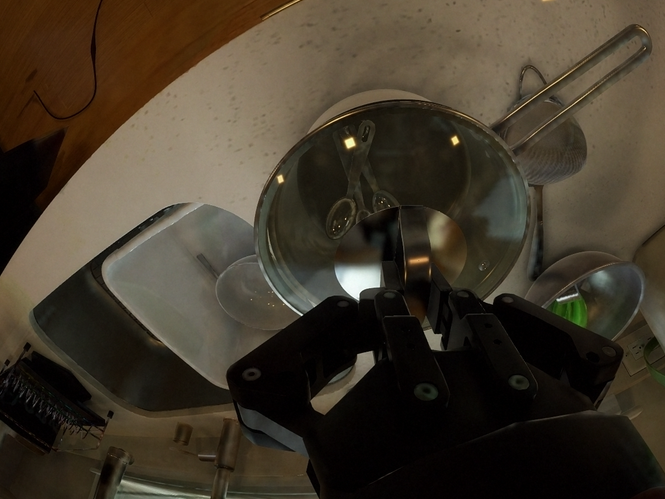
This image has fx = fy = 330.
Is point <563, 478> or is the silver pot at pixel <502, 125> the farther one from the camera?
silver pot at pixel <502, 125>
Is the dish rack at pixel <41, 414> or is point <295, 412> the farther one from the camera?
dish rack at pixel <41, 414>
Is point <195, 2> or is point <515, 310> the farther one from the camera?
point <195, 2>
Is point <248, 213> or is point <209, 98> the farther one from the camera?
point <248, 213>
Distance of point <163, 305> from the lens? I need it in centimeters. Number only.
53.3
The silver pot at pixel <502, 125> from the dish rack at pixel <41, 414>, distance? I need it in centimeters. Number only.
137.7
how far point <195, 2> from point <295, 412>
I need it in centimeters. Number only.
131.1
